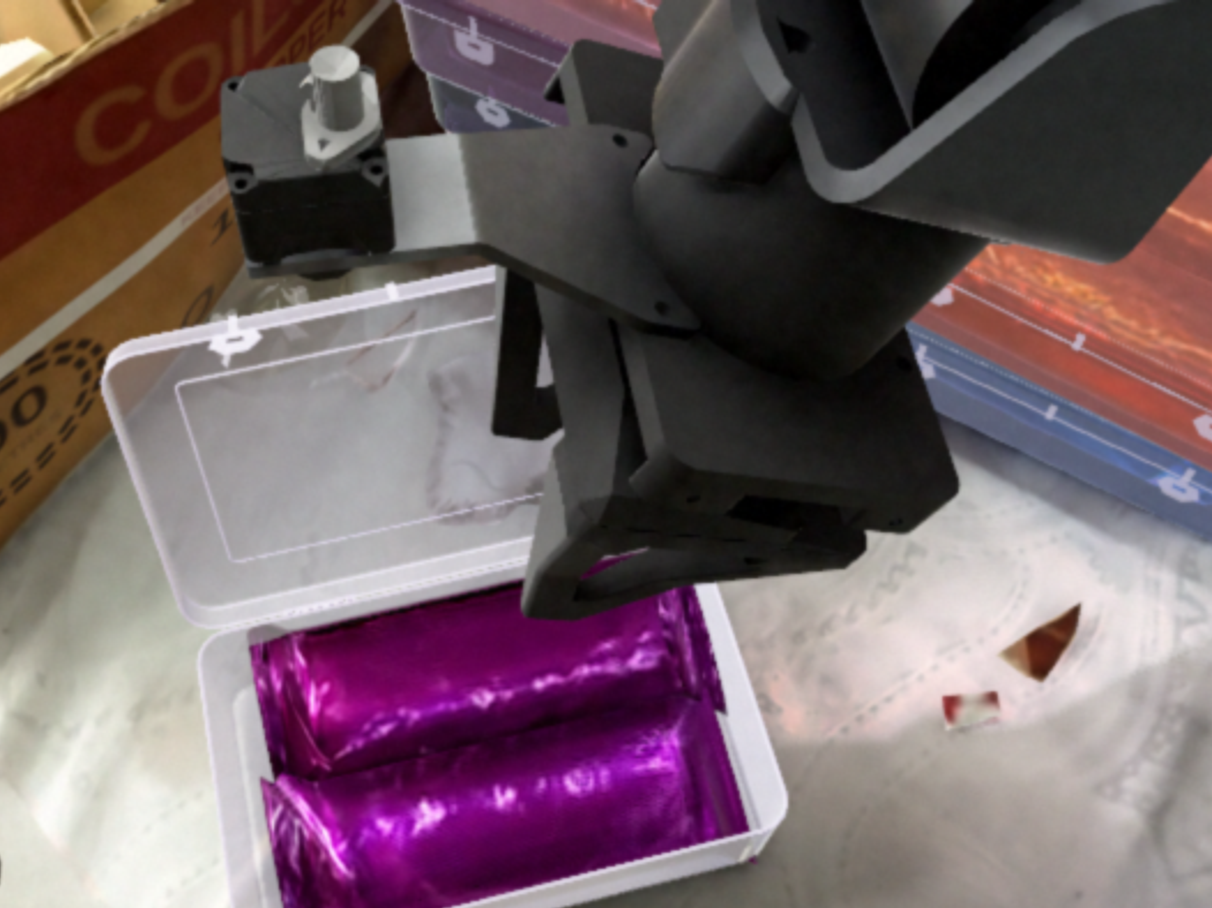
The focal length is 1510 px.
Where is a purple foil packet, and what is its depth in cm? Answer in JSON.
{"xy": [372, 710], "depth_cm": 44.3}
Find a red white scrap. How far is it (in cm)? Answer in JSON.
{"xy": [971, 710], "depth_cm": 47.2}
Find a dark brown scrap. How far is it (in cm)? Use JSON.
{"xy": [1033, 657], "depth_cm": 48.2}
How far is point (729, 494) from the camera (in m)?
0.26
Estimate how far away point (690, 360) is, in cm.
26.5
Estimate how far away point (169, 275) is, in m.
0.48
